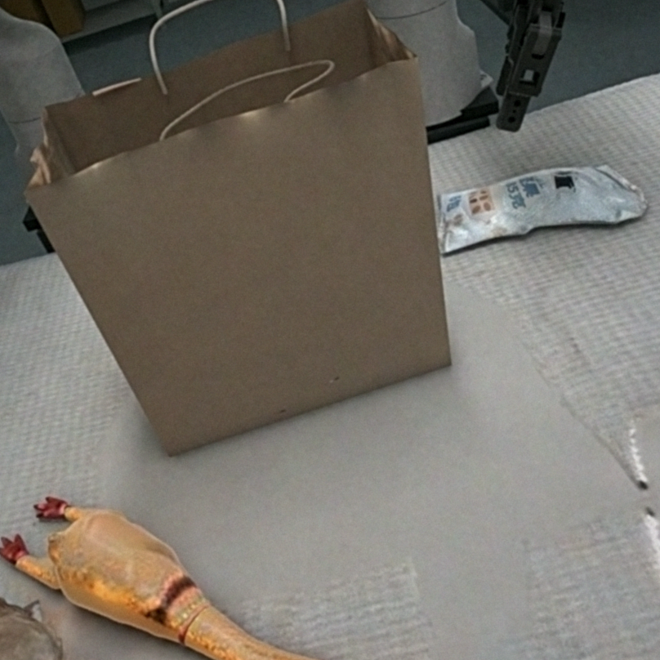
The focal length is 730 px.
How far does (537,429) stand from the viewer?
0.579 meters

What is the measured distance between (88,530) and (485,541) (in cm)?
28.2

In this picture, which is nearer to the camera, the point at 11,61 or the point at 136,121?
the point at 136,121

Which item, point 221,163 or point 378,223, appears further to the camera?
point 378,223

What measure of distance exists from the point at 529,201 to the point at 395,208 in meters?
0.278

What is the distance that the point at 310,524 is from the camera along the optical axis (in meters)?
0.558

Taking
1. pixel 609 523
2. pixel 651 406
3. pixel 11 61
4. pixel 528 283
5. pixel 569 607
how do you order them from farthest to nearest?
pixel 11 61
pixel 528 283
pixel 651 406
pixel 609 523
pixel 569 607

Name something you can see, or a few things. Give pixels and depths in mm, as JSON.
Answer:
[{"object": "orange rubber chicken", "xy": [121, 586], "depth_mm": 495}, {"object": "snack packet", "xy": [483, 219], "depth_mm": 762}, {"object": "brown paper bag", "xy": [295, 189], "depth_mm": 501}]

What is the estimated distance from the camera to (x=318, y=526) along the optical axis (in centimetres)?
55.5

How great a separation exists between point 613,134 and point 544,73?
298 mm

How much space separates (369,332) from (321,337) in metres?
0.041

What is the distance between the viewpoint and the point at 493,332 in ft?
2.182

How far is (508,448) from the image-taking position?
1.875ft

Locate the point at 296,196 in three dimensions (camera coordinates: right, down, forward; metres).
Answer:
(-0.024, -0.094, 0.505)

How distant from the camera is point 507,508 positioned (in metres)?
0.534

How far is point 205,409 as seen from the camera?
610mm

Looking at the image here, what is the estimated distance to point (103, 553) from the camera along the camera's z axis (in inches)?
19.96

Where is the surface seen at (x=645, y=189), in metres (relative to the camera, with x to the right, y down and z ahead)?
(0.324, -0.145, 0.766)
